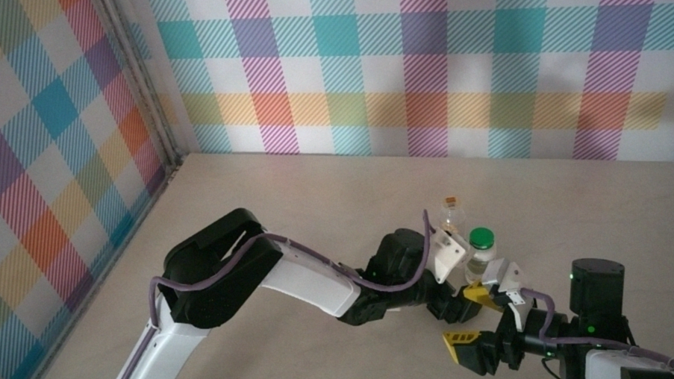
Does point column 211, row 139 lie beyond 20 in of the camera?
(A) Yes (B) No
A
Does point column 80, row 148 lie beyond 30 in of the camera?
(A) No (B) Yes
B
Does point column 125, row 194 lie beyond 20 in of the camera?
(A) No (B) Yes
B
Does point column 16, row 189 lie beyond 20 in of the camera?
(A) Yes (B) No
A
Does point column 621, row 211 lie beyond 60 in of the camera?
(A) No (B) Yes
A
